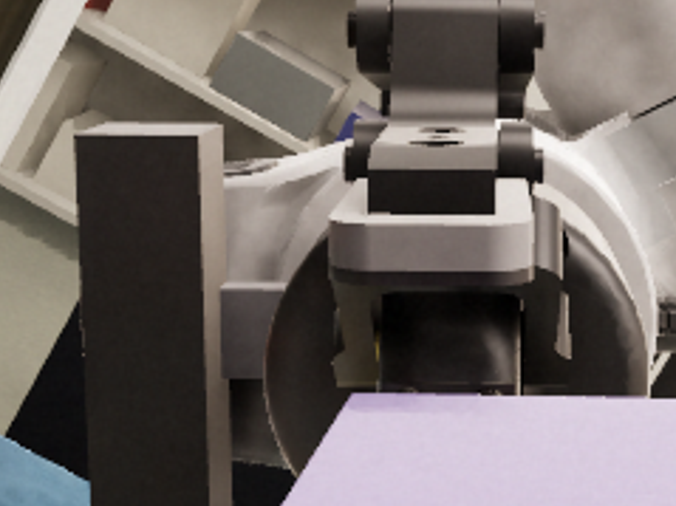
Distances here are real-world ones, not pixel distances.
spatial distance pixel (x=287, y=383) to pixel (x=668, y=264) ... 13.9 centimeters
spatial distance pixel (x=120, y=425) to pixel (x=60, y=385) ... 179.6 centimeters
spatial distance pixel (x=436, y=320) to pixel (x=595, y=481) ... 9.0 centimeters
